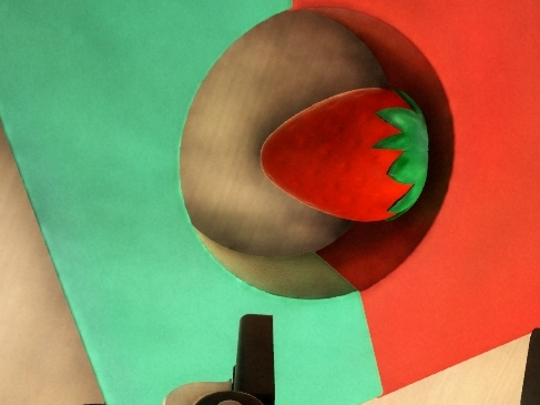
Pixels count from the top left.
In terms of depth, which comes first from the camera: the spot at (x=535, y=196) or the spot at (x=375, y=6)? The spot at (x=375, y=6)
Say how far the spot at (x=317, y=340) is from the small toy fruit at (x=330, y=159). ~5 cm
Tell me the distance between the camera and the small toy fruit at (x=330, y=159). ~20 cm
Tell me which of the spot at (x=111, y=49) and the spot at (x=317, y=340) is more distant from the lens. The spot at (x=317, y=340)
